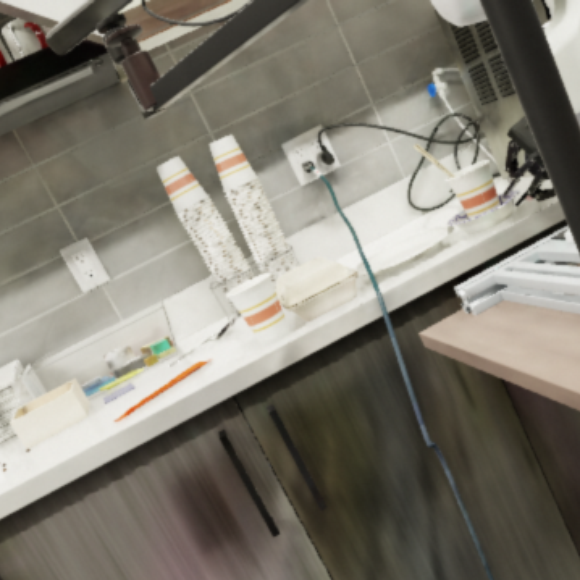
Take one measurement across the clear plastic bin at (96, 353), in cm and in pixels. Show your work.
True size ≈ 31.0 cm
Opposite edges: (40, 390), (171, 325)
Size in the image = sqrt((171 - 40)^2 + (390 - 325)^2) = 146 px
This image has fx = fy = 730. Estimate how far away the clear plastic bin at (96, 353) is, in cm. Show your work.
Distance = focal length * true size / size in the image = 730 * 31.0 / 146 = 155.0 cm
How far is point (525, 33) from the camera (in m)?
0.493
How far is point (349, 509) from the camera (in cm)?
136.5
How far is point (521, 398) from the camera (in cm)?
141.3
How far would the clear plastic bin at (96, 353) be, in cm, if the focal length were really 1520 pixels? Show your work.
Distance = focal length * true size / size in the image = 1520 * 31.0 / 146 = 322.7 cm
